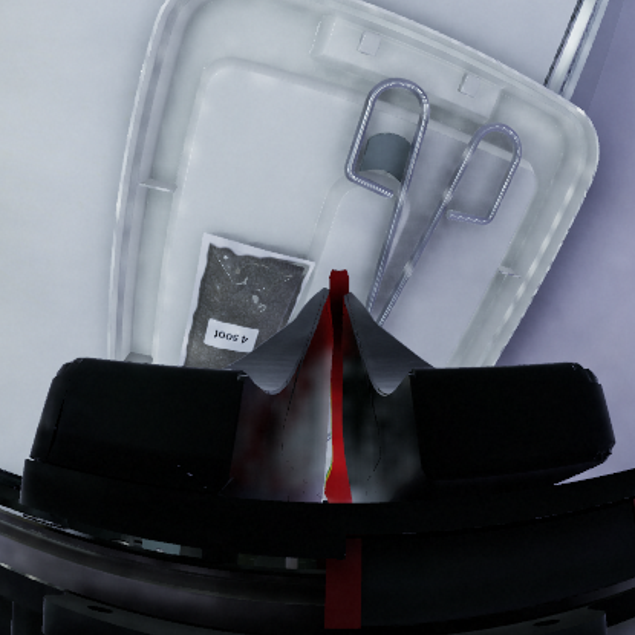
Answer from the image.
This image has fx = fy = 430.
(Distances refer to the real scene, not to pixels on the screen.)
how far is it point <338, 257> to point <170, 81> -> Approximately 4.3 inches.
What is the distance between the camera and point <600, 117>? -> 7.6 inches or so.
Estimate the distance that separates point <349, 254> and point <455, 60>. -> approx 3.9 inches
